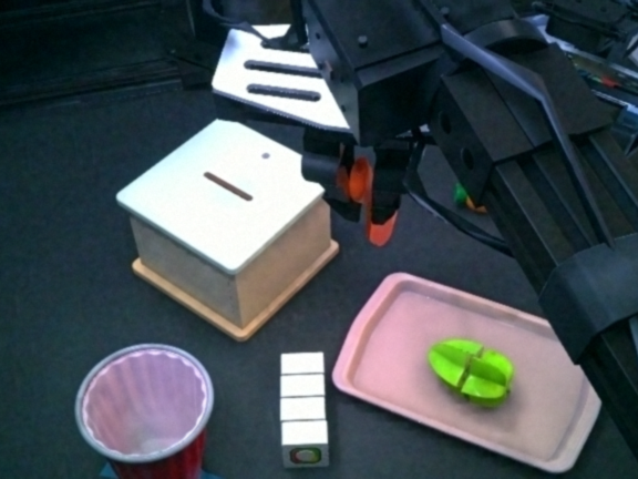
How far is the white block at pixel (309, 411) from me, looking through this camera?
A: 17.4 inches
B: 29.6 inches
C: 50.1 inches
B
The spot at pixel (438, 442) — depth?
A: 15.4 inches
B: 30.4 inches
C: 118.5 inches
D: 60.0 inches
B
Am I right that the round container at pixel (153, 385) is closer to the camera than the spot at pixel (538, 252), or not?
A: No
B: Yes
A
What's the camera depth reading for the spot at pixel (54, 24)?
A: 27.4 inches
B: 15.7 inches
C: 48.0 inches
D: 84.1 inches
C
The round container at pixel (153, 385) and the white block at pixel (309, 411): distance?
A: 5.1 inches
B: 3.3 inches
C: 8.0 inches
A
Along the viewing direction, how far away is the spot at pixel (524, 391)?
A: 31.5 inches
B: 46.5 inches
A
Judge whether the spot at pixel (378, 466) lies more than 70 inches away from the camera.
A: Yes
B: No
B
